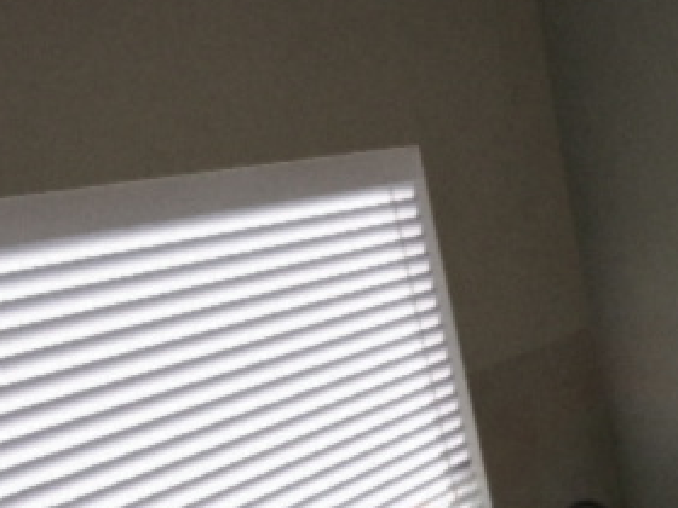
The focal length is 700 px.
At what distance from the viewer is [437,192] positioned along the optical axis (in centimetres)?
161.5

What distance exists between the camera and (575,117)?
180.6 centimetres

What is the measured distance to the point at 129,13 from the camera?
1293 millimetres

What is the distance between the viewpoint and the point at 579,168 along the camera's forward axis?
5.957 feet

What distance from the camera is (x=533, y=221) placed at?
1.778m

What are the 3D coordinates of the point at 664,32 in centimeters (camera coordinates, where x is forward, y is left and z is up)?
(157.3, -73.9, 48.6)

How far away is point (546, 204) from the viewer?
180.9 centimetres

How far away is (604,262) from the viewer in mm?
1794

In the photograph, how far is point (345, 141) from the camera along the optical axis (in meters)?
1.496

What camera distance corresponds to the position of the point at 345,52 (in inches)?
59.91
